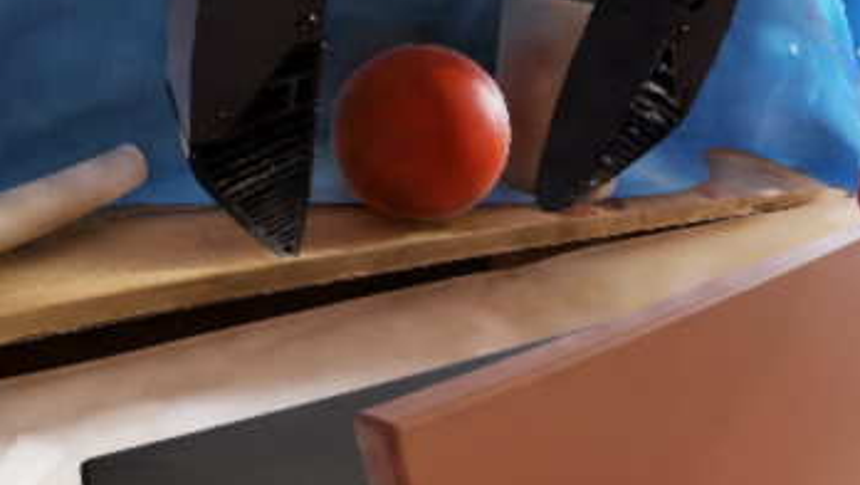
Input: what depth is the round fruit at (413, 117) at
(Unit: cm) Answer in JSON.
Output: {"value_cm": 22.8}
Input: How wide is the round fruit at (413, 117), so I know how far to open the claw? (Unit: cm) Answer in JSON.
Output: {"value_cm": 6.7}
